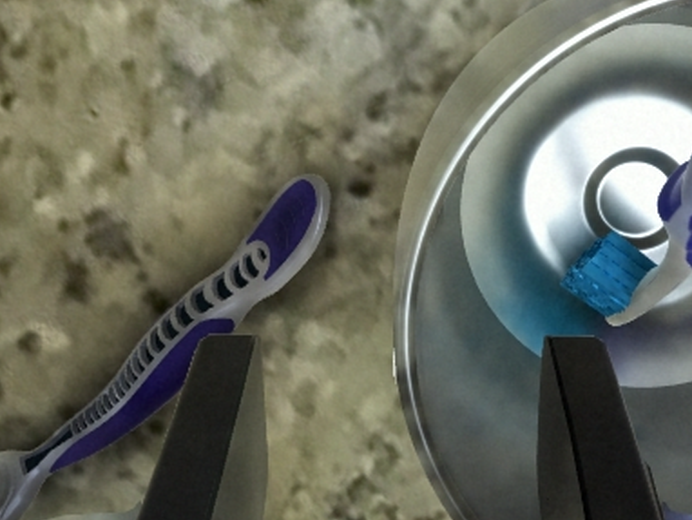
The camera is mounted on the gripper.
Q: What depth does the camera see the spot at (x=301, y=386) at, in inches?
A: 9 inches
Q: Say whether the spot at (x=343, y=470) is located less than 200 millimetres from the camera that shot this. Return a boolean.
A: false
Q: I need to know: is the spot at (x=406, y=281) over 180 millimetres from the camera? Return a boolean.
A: false
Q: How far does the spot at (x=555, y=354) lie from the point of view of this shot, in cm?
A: 11 centimetres
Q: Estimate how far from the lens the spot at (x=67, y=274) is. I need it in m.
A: 0.24 metres
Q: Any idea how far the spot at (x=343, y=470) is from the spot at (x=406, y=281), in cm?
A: 13 centimetres
